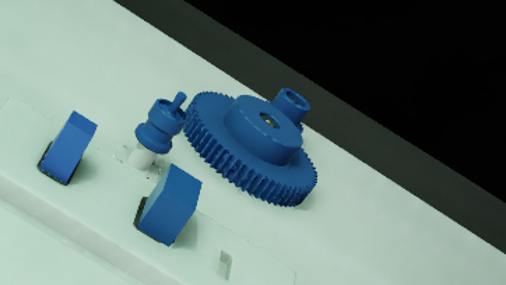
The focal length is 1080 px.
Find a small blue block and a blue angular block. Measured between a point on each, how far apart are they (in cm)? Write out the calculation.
Small blue block: at (77, 129), depth ≈ 33.7 cm
Blue angular block: at (171, 211), depth ≈ 34.1 cm
Offset across the image ≈ 3.9 cm
Depth offset = 34.1 - 33.7 = 0.4 cm
Distance = √(offset across the image² + depth offset²) = √(3.9² + 0.4²) = 3.9 cm
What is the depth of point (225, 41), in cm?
57.6
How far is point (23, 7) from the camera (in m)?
0.445
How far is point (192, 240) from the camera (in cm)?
35.9
